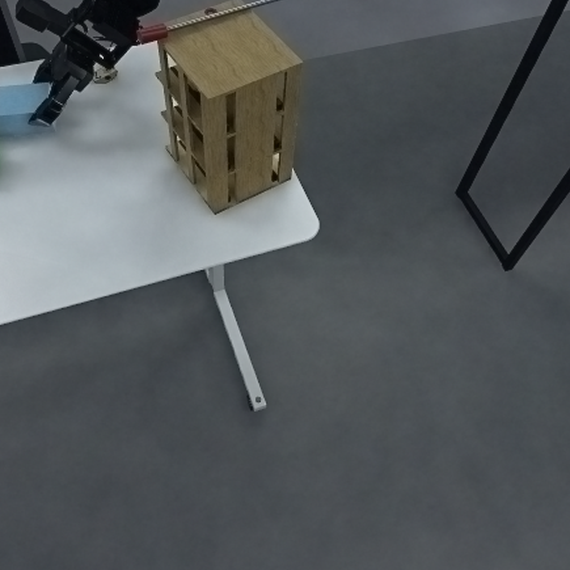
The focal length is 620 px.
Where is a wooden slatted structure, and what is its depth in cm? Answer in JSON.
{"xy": [215, 77], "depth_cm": 88.1}
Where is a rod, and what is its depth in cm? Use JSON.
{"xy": [161, 30], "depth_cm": 90.7}
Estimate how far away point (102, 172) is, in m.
1.114
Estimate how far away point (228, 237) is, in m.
1.046
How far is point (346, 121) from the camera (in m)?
2.338
